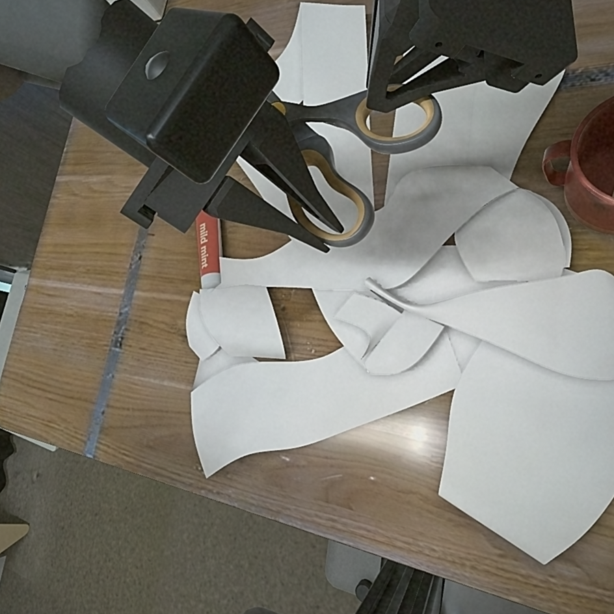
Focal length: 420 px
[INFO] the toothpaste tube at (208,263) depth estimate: 0.50 m
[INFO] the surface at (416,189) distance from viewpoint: 0.41 m
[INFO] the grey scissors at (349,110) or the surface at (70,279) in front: the grey scissors at (349,110)
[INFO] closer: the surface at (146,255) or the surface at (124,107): the surface at (124,107)
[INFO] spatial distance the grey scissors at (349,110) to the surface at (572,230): 0.25 m
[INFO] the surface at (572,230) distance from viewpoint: 0.38 m
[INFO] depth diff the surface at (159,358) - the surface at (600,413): 0.19 m
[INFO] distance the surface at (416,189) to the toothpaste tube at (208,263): 0.25 m
